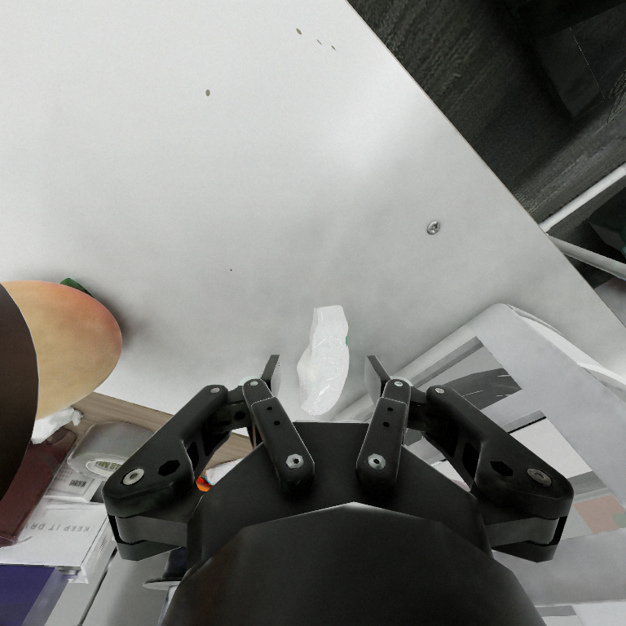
(1) How far would the fingers have to move in a straight line to touch the point at 145,368? I need it in cm.
Solution: Estimated at 14.4 centimeters.
(2) How far is the fingertip position from the point at 614,363? I need it in cm.
Solution: Approximately 24.7 centimeters.
(3) How far is the fingertip position from the point at 121,461? I need it in cm.
Solution: Around 39.6 centimeters, I'd say.
